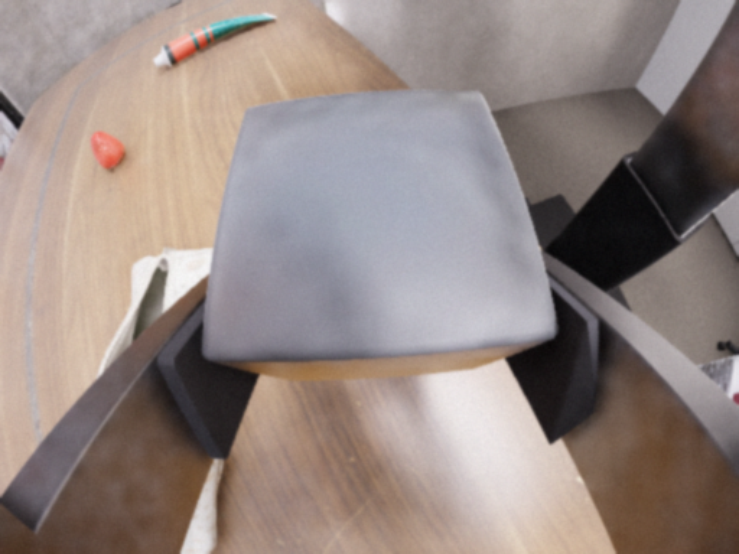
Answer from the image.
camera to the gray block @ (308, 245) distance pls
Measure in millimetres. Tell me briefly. About 49mm.
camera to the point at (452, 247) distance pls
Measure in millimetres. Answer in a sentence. I'd say 48mm.
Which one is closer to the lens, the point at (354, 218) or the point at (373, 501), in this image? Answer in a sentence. The point at (354, 218) is nearer the lens.
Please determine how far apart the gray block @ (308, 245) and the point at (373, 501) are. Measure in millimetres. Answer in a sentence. It's about 169mm.
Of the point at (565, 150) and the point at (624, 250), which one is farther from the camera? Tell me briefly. The point at (565, 150), by depth.
